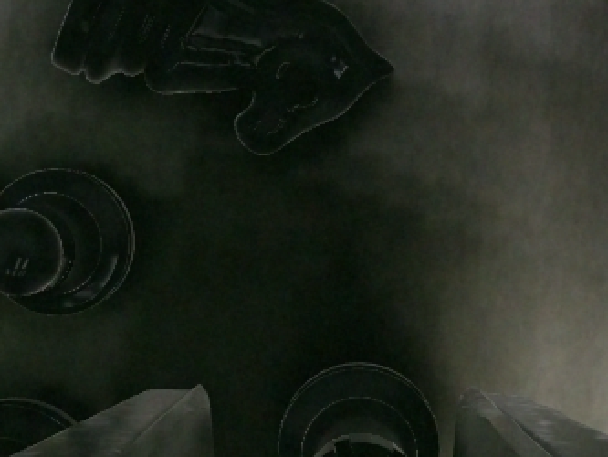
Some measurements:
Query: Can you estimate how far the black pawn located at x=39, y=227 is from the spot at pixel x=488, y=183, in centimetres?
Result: 5.0 centimetres
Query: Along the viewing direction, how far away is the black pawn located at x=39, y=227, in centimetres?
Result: 12.2 centimetres
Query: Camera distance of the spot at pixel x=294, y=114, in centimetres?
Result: 13.5 centimetres
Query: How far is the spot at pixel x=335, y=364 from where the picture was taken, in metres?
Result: 0.144 metres
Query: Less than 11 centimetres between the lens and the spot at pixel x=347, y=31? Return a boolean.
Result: false
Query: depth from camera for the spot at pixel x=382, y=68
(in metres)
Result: 0.137 metres
